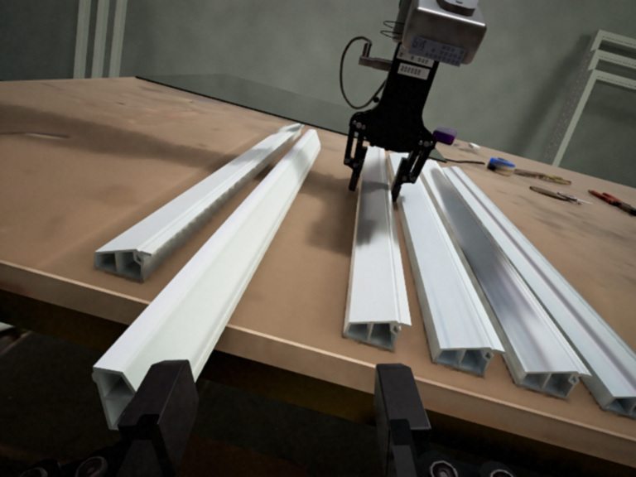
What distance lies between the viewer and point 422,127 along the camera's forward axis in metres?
0.370

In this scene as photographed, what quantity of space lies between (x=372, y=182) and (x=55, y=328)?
0.324m

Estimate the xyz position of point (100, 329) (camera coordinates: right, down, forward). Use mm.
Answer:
(-127, 53, 218)

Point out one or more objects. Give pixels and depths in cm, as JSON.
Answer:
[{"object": "blue tape measure", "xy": [501, 166], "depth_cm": 77.7}, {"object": "white profile", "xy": [446, 281], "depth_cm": 25.0}, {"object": "red handled pliers", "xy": [600, 196], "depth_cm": 81.2}]

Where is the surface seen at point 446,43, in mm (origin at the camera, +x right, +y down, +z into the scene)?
(79, -120, 228)

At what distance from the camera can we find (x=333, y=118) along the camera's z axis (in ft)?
2.965

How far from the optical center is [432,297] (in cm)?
23.6

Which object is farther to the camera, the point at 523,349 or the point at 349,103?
the point at 349,103

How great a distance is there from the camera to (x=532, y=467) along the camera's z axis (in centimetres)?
22.3

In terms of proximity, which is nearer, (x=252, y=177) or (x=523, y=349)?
(x=523, y=349)

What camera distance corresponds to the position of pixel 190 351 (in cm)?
14.7

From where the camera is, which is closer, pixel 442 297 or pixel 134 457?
pixel 134 457

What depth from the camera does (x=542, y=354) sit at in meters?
0.203

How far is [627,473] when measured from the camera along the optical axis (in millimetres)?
215

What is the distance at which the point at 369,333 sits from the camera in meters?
0.196

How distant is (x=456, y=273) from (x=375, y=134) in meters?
0.182

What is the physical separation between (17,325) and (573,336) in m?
0.343

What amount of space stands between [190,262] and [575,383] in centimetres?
20.4
